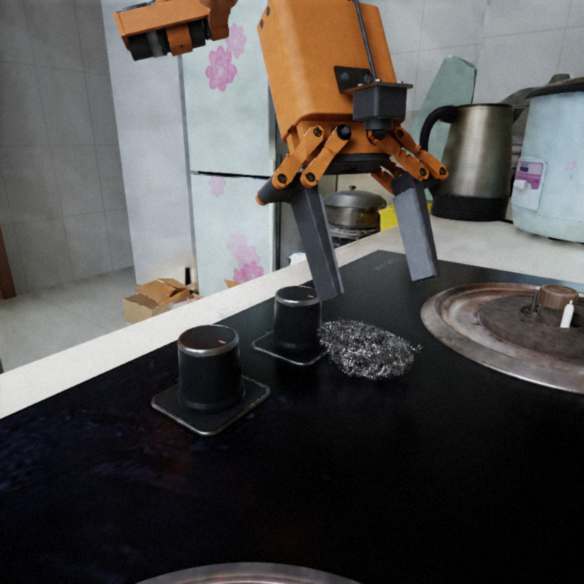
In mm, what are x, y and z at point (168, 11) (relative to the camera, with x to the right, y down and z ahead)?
(-157, -356, 529)

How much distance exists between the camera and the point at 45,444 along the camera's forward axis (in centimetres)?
22.0

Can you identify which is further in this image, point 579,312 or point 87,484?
point 579,312

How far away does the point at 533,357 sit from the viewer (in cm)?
31.2

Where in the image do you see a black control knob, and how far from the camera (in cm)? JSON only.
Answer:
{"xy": [213, 389], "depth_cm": 23.8}

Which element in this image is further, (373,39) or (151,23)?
(151,23)

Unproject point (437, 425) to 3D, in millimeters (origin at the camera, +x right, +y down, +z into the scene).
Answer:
(83, 76, 238)

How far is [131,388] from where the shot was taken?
0.270 m

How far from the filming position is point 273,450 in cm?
21.7

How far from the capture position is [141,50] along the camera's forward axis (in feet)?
1.833

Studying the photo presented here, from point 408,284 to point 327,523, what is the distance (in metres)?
0.332

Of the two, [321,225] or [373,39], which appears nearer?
[321,225]

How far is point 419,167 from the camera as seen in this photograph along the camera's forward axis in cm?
28.7

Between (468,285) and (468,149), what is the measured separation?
523 millimetres

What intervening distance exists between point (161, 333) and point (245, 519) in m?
0.216

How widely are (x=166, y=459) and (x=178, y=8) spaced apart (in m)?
0.554

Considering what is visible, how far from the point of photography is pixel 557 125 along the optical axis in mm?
657

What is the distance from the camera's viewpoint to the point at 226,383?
0.792 feet

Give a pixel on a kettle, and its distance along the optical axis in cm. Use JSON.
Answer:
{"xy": [466, 156], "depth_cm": 85.0}
